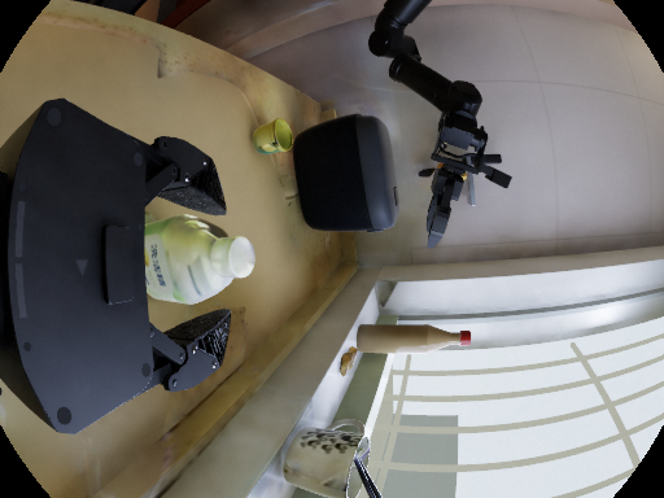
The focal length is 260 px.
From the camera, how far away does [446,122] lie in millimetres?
419

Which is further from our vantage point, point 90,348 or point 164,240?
point 164,240

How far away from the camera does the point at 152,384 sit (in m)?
0.080

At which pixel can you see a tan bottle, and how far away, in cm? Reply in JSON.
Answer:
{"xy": [422, 337], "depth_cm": 47.6}

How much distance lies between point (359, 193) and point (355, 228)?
0.295ft

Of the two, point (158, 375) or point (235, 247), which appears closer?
point (158, 375)

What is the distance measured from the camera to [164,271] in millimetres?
210

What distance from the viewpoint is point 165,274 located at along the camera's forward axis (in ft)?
0.690

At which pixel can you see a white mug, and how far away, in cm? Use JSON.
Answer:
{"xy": [319, 462], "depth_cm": 22.3}

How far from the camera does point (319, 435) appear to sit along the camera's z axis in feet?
0.868

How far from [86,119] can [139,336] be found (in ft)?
0.210

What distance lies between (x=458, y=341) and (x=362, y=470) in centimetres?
35.1

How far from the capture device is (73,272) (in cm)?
3.9

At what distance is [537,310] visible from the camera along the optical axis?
1.841ft

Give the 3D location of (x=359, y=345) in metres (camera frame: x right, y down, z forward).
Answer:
(0.059, 0.205, 0.522)

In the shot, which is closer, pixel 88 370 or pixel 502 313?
pixel 88 370

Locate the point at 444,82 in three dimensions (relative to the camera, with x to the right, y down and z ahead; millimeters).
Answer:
(243, -361, 443)

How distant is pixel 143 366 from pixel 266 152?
0.463 m

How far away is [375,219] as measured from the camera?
0.559 metres
